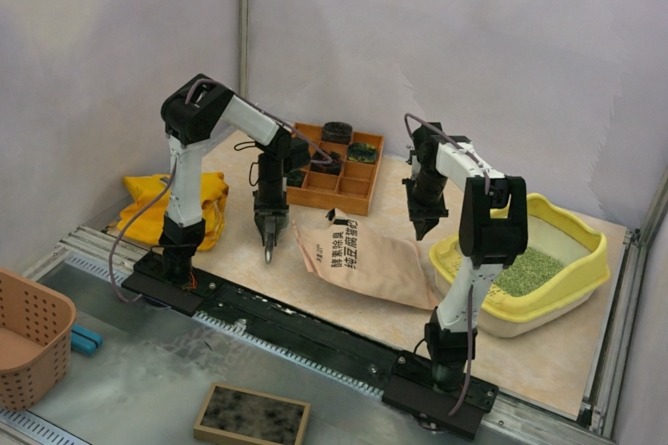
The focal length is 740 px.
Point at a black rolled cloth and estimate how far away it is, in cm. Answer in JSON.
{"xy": [334, 128], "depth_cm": 210.0}
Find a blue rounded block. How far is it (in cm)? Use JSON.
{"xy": [87, 346], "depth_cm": 143.1}
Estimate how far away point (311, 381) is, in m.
1.427
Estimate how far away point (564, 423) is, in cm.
138.4
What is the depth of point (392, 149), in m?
2.166
